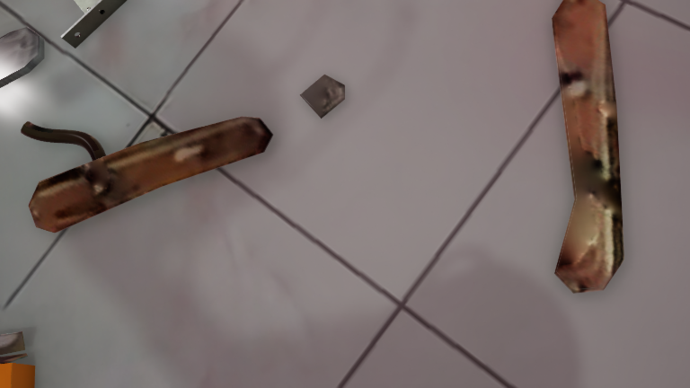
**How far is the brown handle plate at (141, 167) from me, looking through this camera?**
55.2 cm

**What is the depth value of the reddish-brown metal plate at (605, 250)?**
44.1 cm

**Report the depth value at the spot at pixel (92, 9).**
61.7 cm

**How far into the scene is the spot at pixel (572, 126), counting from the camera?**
47.1 cm

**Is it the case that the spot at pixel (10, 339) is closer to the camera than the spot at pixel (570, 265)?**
no

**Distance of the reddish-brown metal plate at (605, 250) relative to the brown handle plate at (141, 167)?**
38.5 cm

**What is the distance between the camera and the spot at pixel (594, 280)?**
43.7 cm

